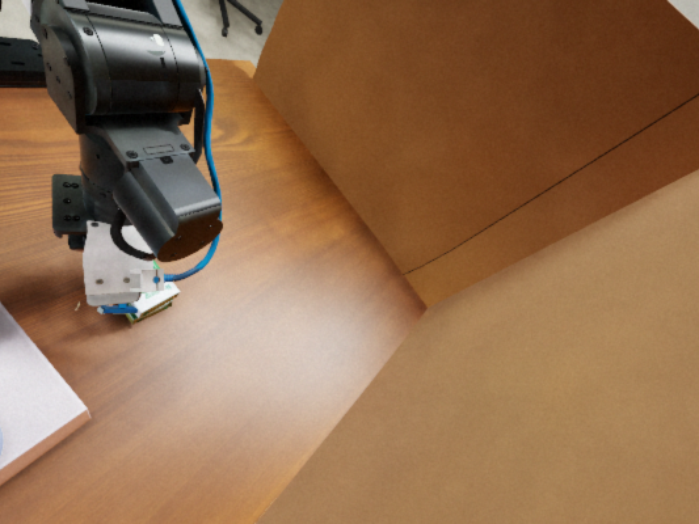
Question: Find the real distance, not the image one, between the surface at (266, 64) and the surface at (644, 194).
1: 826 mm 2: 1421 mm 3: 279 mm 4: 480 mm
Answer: 1: 826 mm

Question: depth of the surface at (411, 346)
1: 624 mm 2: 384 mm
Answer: 1: 624 mm

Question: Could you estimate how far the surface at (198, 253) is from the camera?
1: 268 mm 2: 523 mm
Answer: 2: 523 mm

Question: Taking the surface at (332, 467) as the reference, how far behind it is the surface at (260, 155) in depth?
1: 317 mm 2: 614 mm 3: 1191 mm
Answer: 1: 317 mm

